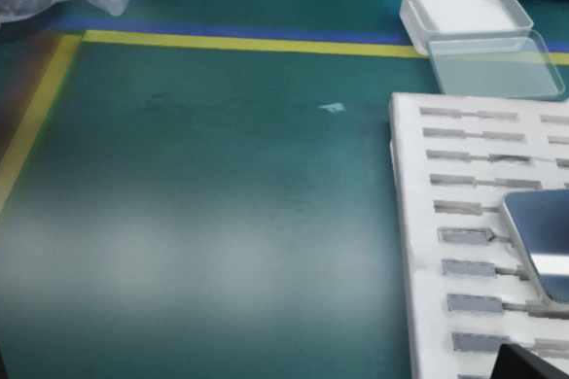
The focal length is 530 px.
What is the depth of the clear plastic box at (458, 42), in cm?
38.5
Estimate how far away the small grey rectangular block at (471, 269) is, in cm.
26.0
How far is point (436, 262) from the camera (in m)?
0.262
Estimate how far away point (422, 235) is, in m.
0.272
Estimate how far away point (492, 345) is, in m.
0.236
